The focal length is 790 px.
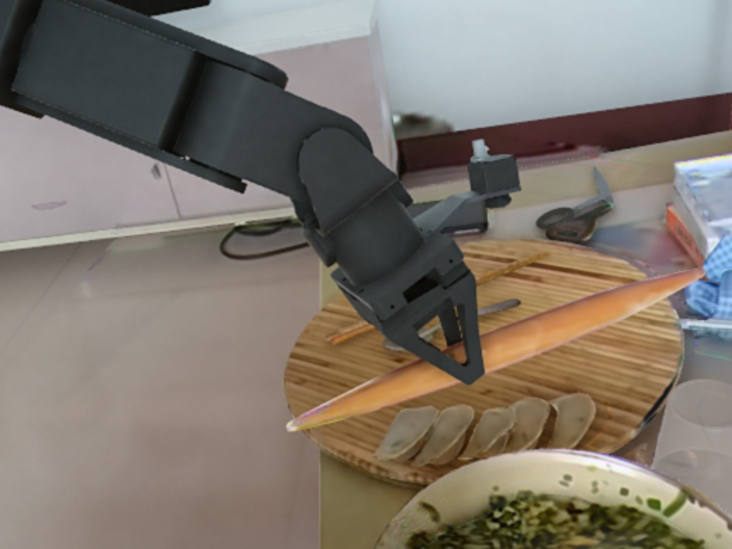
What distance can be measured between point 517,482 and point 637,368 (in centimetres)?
19.6

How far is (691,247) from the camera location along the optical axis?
2.648ft

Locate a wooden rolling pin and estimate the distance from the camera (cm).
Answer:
(534, 330), 55.3 cm

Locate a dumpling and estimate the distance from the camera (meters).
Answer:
(566, 406), 0.589 meters

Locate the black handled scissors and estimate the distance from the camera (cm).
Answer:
(566, 222), 90.3 cm

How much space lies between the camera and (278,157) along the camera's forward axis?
1.518 feet

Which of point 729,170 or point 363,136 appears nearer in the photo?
point 363,136

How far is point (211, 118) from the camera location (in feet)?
1.483

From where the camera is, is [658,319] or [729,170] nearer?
[658,319]

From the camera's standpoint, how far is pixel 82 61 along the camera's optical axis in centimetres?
45.5

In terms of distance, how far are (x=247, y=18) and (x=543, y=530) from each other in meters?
1.769

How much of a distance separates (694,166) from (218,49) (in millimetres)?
568

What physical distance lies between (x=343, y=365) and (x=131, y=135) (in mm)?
341

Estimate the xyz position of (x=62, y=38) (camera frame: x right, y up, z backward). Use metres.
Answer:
(-0.180, 0.140, -0.456)

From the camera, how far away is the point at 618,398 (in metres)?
0.621

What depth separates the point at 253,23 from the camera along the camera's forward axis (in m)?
1.940

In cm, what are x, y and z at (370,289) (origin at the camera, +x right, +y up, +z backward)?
(0.2, -1.0, -49.4)

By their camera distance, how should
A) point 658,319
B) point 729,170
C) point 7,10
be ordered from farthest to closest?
point 729,170
point 658,319
point 7,10

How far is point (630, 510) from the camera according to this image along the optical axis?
47.8cm

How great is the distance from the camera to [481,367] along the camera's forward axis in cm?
53.8
